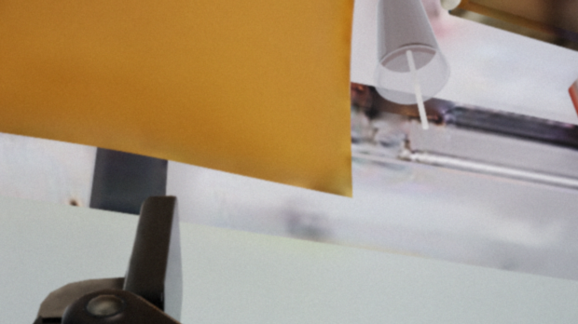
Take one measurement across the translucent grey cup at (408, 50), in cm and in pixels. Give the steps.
Real span ~ 8.3 cm
Endpoints: (375, 50), (441, 50)
Span in the image = 441 - 375 = 66 px
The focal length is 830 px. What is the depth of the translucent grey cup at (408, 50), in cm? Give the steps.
Depth = focal length * real span / span in the image = 830 * 8.3 / 66 = 104.4 cm
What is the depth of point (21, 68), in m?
0.67
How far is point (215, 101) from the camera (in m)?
0.70
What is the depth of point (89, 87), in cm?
68.2
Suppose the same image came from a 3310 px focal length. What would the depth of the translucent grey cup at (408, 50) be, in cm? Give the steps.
Depth = focal length * real span / span in the image = 3310 * 8.3 / 66 = 416.3 cm
